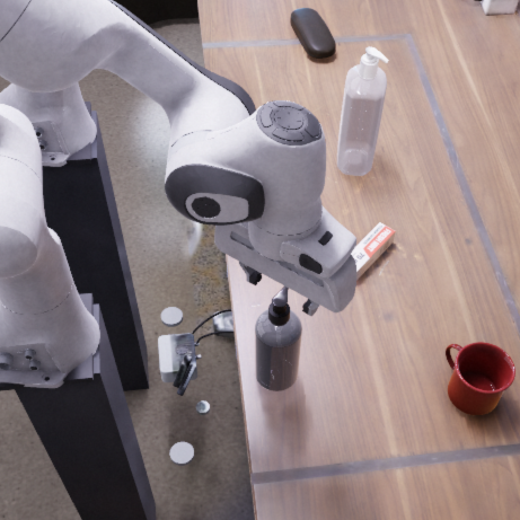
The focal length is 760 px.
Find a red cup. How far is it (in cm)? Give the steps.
Position in the image: (469, 394)
Opposite edges: (479, 341), (483, 414)
Size in the image = sqrt((483 - 479)^2 + (414 - 341)^2) = 73 px
Physical size: about 11.4 cm
Distance from the camera = focal length * physical size / size in the image = 760 * 11.4 / 73 = 118.7 cm
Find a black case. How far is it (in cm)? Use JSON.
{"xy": [314, 25], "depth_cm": 165.7}
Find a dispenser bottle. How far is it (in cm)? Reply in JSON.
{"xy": [360, 121], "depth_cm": 134.9}
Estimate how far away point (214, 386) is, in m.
2.227
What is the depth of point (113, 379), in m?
1.385
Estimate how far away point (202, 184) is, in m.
0.808
